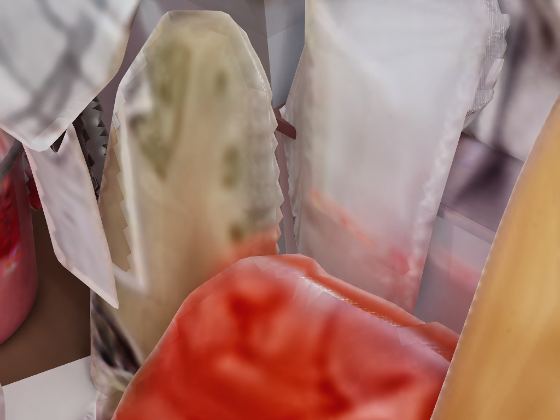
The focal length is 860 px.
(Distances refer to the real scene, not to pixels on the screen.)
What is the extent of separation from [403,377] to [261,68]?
0.444ft

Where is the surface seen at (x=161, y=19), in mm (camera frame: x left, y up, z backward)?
(49, 78, -354)

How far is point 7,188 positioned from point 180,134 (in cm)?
17.4

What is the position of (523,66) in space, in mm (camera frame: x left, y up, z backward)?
(-103, 61, -363)

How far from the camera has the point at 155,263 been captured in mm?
417

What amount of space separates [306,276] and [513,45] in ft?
0.428

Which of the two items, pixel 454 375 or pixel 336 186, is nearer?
pixel 454 375

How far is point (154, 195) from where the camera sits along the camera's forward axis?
39.2 cm

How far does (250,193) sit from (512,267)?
0.130 meters

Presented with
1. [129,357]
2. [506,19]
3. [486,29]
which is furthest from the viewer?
[129,357]

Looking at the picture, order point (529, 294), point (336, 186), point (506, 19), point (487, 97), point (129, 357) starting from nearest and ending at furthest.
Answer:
1. point (529, 294)
2. point (506, 19)
3. point (487, 97)
4. point (336, 186)
5. point (129, 357)

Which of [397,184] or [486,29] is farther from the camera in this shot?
[397,184]

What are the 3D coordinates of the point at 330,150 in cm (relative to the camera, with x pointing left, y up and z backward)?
(-2.4, 2.8, -40.3)

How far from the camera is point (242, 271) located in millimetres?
354

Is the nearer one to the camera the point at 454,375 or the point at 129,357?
the point at 454,375

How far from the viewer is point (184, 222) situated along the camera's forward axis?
389mm

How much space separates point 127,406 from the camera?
36.9cm

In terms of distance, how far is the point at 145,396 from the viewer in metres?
0.365

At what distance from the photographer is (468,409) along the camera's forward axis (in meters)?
0.266

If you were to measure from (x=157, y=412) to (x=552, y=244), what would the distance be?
183 mm

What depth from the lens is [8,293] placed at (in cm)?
53.3

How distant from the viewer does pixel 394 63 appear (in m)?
0.358

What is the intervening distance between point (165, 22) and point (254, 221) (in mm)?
93
